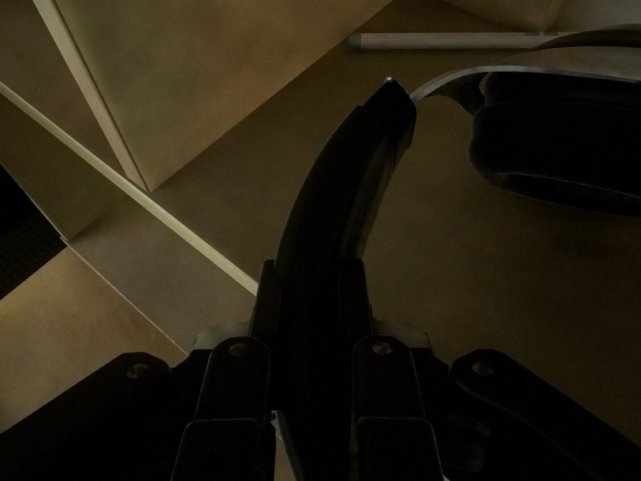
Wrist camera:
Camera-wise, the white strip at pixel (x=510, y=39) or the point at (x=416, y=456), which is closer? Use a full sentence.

Of the white strip at pixel (x=510, y=39) and the point at (x=416, y=456), the camera is closer to the point at (x=416, y=456).

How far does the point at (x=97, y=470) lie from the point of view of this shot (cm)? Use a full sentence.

The camera is separated from the point at (x=97, y=470) by 9.7 cm.

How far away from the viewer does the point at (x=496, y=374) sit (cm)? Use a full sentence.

The point at (x=496, y=374) lies at roughly 9.4 cm from the camera.

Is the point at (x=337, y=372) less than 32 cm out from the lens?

Yes

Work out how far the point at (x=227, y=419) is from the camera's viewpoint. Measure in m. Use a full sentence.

In this image, the depth of the point at (x=227, y=419) is roughly 0.080 m.

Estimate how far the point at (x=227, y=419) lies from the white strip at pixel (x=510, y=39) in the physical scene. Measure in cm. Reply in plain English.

Straight-line distance, the white strip at pixel (x=510, y=39) to the point at (x=227, y=419): 29.4 cm.

